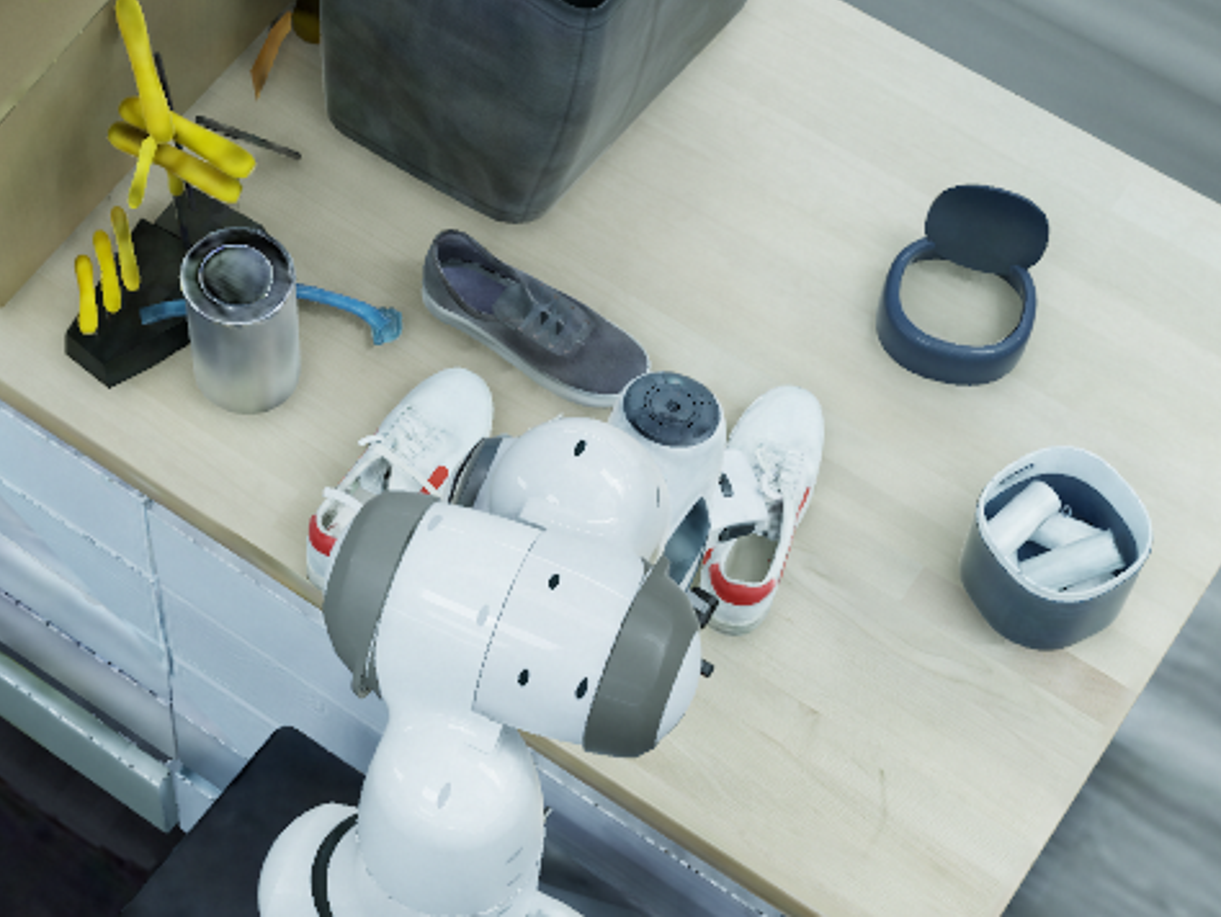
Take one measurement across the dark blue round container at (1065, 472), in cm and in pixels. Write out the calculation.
Real size ≈ 17.1 cm
Edge pixels: (1007, 639), (1099, 456)
Apparent size = √((1099 − 1007)² + (639 − 456)²) = 205 px
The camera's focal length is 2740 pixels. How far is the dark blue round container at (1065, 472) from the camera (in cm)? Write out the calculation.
Distance = focal length × real size ÷ apparent size = 2740 × 17.1 ÷ 205 = 228.6 cm
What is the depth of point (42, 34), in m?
2.202
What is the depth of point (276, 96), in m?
2.593
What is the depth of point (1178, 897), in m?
3.102
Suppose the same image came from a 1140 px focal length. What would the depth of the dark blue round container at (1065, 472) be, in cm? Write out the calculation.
Distance = focal length × real size ÷ apparent size = 1140 × 17.1 ÷ 205 = 95.1 cm
